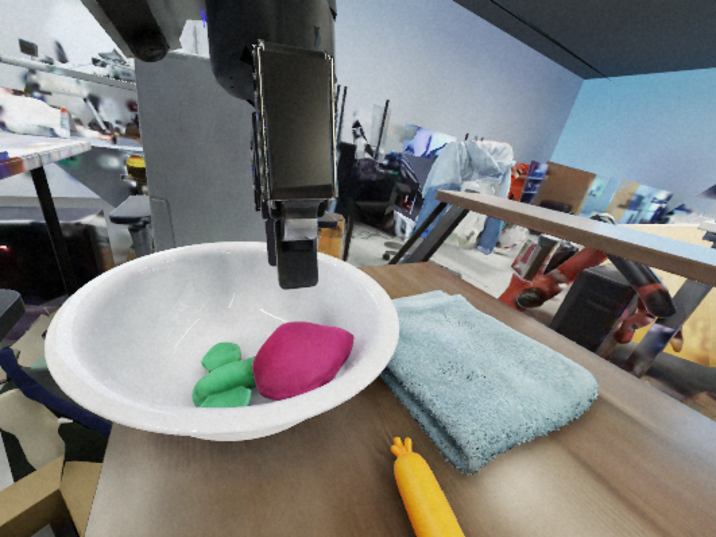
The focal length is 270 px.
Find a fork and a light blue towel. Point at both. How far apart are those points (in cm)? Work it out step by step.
Fork: at (411, 475), depth: about 14.7 cm
Light blue towel: at (468, 371), depth: about 21.8 cm
Offset in the image plane: about 7.2 cm
Depth offset = 21.8 - 14.7 = 7.1 cm
Straight-line distance = sqrt(offset in the image plane^2 + depth offset^2) = sqrt(7.2^2 + 7.1^2) = 10.1 cm
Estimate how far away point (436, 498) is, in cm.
13.8
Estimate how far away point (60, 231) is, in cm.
105.6
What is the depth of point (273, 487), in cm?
15.0
